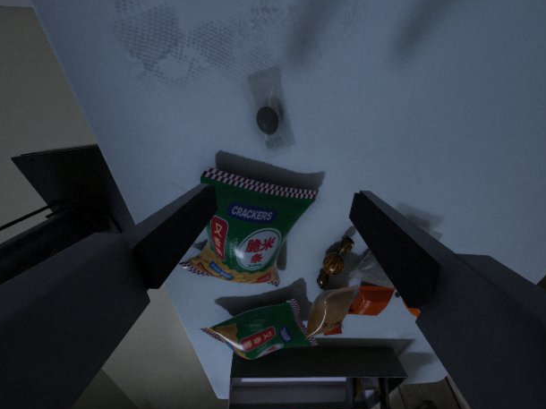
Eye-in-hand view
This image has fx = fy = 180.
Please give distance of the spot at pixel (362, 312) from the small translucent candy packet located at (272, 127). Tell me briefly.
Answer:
It comes to 26.7 centimeters.
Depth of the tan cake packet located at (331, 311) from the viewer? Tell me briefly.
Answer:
About 19.7 centimeters from the camera.
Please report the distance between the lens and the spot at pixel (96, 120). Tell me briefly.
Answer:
It's roughly 14.1 centimeters from the lens.
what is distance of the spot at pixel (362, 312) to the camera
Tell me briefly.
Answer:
Approximately 24.8 centimeters.
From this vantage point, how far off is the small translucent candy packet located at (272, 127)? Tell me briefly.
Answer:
13.7 centimeters, roughly.
